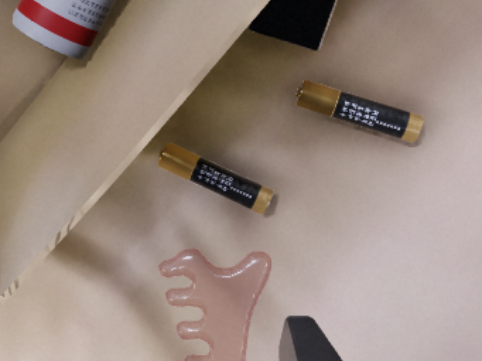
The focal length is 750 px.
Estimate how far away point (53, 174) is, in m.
0.236
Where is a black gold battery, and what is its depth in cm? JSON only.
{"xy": [339, 104], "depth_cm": 26.8}
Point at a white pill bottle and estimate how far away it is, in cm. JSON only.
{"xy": [58, 14], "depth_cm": 25.3}
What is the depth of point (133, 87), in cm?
22.5
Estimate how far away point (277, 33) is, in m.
0.262
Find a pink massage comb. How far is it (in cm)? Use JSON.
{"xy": [222, 310], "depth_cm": 28.5}
